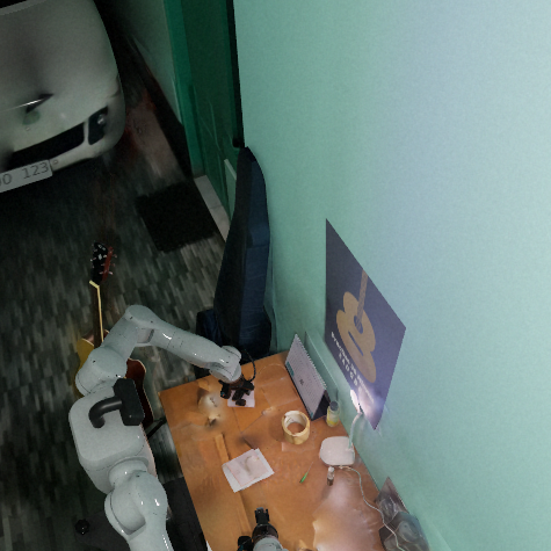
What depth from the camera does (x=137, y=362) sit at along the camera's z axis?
240.7cm

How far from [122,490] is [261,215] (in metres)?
1.074

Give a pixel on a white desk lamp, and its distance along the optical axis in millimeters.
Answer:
(333, 457), 2004 millimeters

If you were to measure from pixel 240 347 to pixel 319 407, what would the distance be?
517 mm

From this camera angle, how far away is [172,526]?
196.3 cm

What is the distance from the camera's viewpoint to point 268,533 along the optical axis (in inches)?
63.85

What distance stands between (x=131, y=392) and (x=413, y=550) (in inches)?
37.19

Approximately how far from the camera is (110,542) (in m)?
2.421

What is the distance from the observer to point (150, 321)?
1.881m

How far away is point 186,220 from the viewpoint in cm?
374.8

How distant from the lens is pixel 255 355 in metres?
2.611

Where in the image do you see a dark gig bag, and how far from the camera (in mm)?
(244, 318), 2428 mm

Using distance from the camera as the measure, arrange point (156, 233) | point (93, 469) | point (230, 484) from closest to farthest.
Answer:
point (93, 469)
point (230, 484)
point (156, 233)

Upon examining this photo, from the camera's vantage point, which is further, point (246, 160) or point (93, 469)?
point (246, 160)

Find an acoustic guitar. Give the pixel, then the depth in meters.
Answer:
(99,251), 2.063 meters

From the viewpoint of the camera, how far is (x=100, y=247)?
6.744 feet

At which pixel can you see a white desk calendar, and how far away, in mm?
(301, 362), 2137 mm

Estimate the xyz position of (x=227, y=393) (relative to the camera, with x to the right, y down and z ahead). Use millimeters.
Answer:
(-161, 402, 2036)

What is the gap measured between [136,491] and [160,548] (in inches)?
5.42

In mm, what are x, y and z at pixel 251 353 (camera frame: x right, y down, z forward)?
(-104, 333, 2587)

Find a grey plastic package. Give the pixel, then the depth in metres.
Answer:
(410, 544), 1.748 metres

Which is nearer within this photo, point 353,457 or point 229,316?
point 353,457
